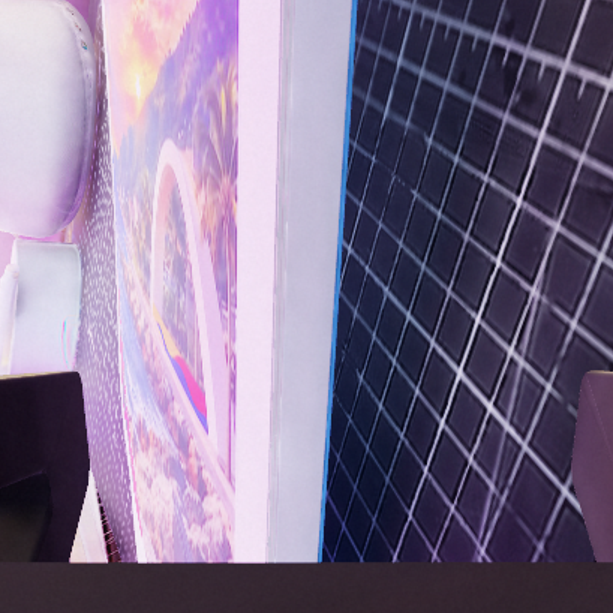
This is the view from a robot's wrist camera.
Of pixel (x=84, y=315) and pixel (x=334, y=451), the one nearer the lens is pixel (x=334, y=451).
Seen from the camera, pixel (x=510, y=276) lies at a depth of 12.4 cm.
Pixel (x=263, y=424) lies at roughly 13.2 cm from the camera.
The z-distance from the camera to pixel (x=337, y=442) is 17.7 cm.
